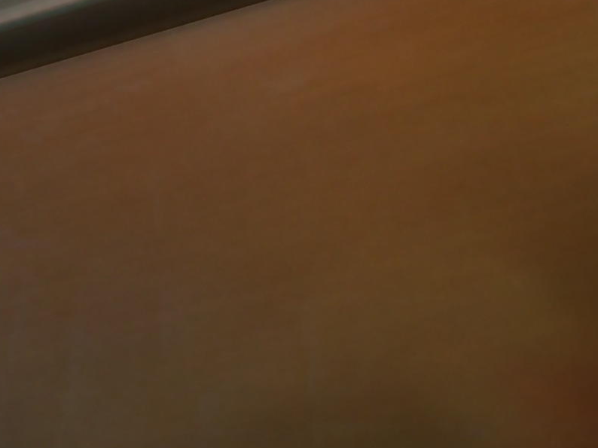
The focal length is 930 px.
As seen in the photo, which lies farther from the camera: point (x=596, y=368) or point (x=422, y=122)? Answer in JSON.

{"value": "point (x=422, y=122)"}

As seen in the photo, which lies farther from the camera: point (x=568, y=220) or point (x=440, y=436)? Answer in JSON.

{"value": "point (x=568, y=220)"}

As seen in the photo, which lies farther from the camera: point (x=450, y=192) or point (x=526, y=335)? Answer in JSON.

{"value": "point (x=450, y=192)"}

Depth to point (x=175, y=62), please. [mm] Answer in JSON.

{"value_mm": 488}

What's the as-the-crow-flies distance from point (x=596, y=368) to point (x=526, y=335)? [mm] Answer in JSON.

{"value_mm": 24}

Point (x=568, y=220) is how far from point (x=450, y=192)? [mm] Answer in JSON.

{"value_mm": 47}

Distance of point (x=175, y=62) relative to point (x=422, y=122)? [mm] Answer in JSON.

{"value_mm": 167}

